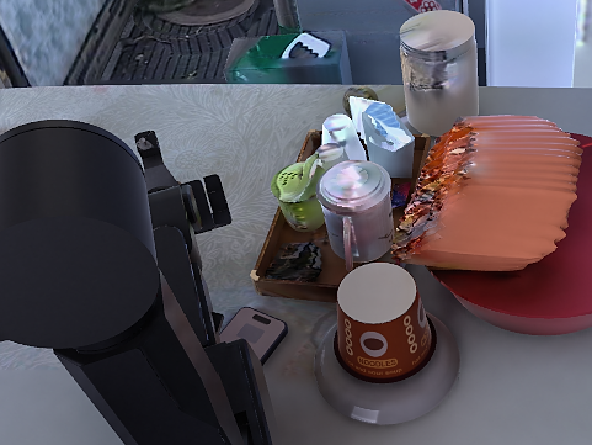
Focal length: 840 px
- Roughly how much farther back than the spot at x=88, y=388 is the translucent lid at x=403, y=402? Tell me briefly.
- By about 28.5 centimeters.
- Ranking the spot at x=165, y=305 and the orange package at x=488, y=200 by distance from the camera, which comes out farther? Answer in a sentence.
- My answer is the orange package at x=488, y=200.
- Range to the spot at x=165, y=293? Answer in a sentence.
- Its depth is about 63.8 centimeters.
- Report the depth value at the spot at x=347, y=142. Tell me briefly.
- Maybe 118.4 centimeters.
- What's the camera depth reading for the spot at x=398, y=178? Tell me briefly.
- Roughly 119.6 centimeters.
- From where this photo was taken, how far away is the spot at x=363, y=257? Answer in a sentence.
- The spot at x=363, y=257 sits about 107.6 centimeters away.
- How far away does the spot at x=385, y=223 sit from the point where this was shot? Tell me briefly.
- Roughly 105.6 centimeters.
- Estimate how far the orange package at x=488, y=200 lies from the spot at x=165, y=305 in the physical scene. Tell me briefly.
- ~41.9 centimeters
